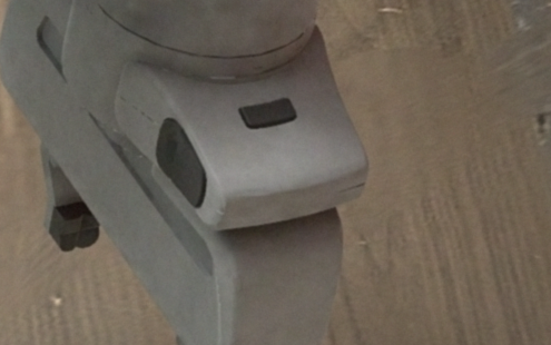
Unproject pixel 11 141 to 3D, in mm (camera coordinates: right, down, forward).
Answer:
(-119, -14, 1840)

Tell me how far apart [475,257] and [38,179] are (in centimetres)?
20.2

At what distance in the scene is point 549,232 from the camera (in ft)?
5.847

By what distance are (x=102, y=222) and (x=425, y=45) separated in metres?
0.353

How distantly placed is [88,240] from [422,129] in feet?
0.862

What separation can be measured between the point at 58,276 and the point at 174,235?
11.59 inches

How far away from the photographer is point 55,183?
1.597m

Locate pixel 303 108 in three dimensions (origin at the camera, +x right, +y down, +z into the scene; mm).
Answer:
(10, -23, 1462)

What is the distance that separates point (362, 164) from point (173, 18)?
3.41 inches

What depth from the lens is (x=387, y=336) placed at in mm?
1749

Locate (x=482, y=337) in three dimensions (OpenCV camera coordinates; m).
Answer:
(0.088, 0.071, 1.745)

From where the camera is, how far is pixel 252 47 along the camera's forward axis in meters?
1.450

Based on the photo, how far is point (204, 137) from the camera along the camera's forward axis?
1441 mm

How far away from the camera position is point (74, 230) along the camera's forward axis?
1.601 meters

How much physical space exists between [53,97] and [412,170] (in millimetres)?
291

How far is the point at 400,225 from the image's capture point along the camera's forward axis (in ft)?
5.875

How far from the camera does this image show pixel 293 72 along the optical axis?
4.819ft

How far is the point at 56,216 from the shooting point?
5.251 feet
